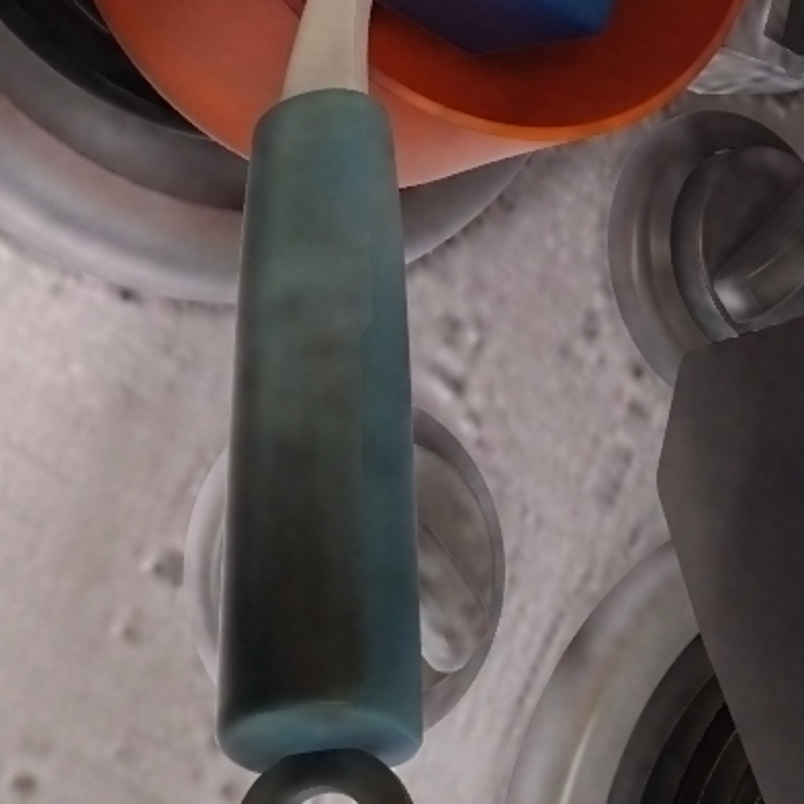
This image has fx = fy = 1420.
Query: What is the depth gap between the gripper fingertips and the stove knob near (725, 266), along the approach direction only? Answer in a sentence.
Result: The gripper's remaining advance to be level with the stove knob near (725, 266) is 12.8 centimeters.
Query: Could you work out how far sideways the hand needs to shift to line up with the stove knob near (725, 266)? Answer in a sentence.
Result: The lateral move that lines the hand up with the stove knob near (725, 266) is 7.2 centimeters right.
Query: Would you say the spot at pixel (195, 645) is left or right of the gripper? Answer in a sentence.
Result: Relative to the gripper, the spot at pixel (195, 645) is on the left.
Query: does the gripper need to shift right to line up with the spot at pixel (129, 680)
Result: No
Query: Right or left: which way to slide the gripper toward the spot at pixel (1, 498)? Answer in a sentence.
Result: To grasp the spot at pixel (1, 498), the jaws have to slide left.
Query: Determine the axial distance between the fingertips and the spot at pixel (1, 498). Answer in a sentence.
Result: Only counting the approach direction, the spot at pixel (1, 498) is forward of the fingertip plane by 6.7 centimeters.
